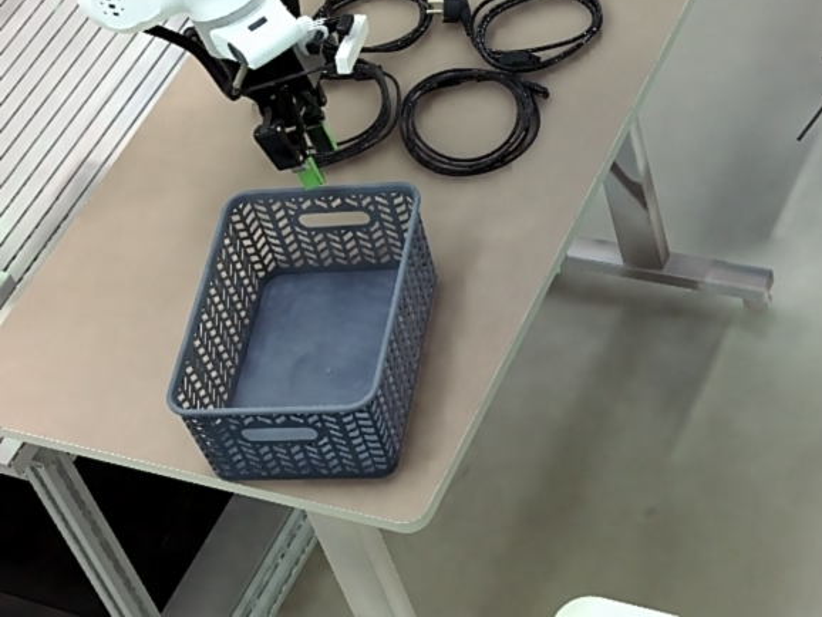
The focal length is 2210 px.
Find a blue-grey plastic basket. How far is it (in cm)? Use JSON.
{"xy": [315, 353], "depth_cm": 237.7}
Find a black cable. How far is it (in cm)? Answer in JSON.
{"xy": [343, 154], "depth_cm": 257.2}
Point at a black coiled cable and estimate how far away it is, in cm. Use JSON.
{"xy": [454, 77], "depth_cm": 263.0}
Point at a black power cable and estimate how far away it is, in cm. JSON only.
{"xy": [450, 12], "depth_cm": 268.4}
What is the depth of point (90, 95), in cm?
299.7
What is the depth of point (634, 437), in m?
3.364
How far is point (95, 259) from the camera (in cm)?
254.9
